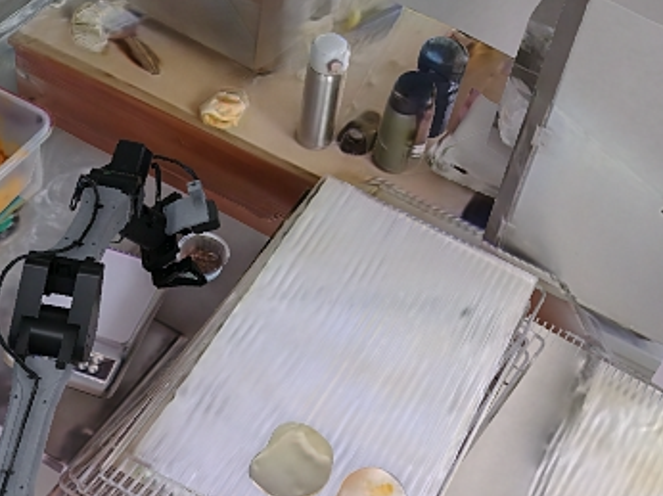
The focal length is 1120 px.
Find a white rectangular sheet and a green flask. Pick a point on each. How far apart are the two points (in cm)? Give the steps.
White rectangular sheet: at (439, 320), depth ≈ 169.0 cm
Green flask: at (414, 90), depth ≈ 183.4 cm
Offset in the image plane ≈ 35.0 cm
Depth offset = 183.4 - 169.0 = 14.4 cm
Straight-line distance = √(offset in the image plane² + depth offset²) = √(35.0² + 14.4²) = 37.8 cm
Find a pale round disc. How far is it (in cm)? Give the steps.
Pixel: (286, 468)
Opposite edges: (267, 444), (323, 487)
Apparent span = √((323 - 267)² + (487 - 444)²) = 71 px
Real span ≈ 9.4 cm
Depth = focal length × real span / apparent span = 1120 × 9.4 / 71 = 148.3 cm
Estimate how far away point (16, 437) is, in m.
1.311
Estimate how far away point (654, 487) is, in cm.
174.2
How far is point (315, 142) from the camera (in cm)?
194.1
